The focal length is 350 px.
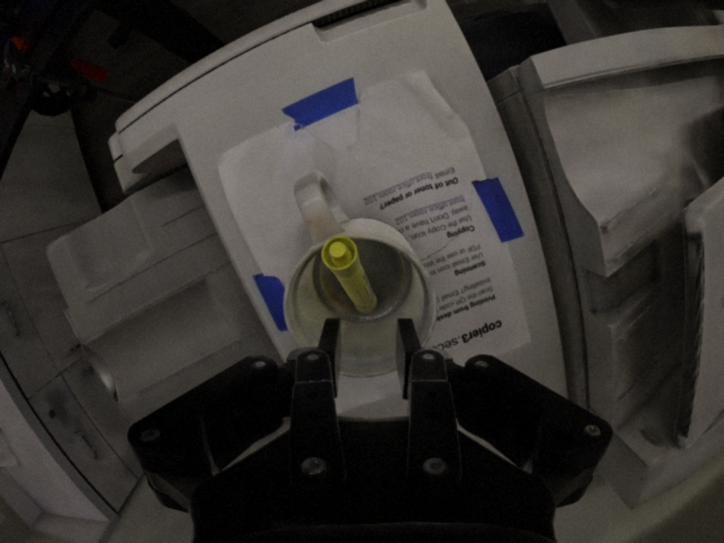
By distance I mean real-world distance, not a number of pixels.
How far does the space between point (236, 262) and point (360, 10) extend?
265 millimetres

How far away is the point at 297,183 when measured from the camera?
19.9cm

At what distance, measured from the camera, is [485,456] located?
0.244ft

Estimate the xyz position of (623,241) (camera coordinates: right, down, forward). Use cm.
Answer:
(21.8, -2.5, 23.3)

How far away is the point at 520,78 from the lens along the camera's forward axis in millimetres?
240

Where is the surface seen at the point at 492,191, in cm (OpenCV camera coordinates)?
(11.5, -7.0, 28.7)

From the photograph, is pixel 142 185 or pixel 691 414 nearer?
pixel 691 414

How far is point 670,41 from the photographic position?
18.7 cm

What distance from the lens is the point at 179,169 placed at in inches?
15.02

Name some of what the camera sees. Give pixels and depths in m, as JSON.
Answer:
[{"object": "yellow highlighter", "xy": [369, 300], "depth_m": 0.254}]

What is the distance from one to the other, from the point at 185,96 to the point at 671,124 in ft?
1.590

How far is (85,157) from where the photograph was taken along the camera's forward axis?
3.908ft

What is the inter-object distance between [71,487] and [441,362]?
3.971 feet

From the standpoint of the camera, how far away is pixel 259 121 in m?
0.273

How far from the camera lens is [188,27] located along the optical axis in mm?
461

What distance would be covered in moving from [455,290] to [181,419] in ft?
0.877

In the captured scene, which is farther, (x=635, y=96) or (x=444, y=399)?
(x=635, y=96)
